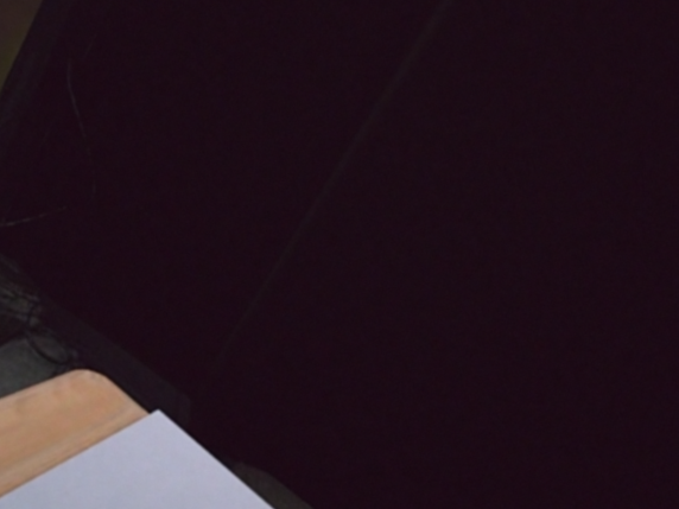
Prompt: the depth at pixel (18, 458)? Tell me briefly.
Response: About 47.9 cm.

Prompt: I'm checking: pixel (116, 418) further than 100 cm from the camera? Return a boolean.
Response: False

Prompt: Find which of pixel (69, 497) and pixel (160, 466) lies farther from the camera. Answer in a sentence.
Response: I think pixel (160, 466).

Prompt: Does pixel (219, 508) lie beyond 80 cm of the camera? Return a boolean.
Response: False

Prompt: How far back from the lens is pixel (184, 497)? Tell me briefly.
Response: About 51.2 cm.

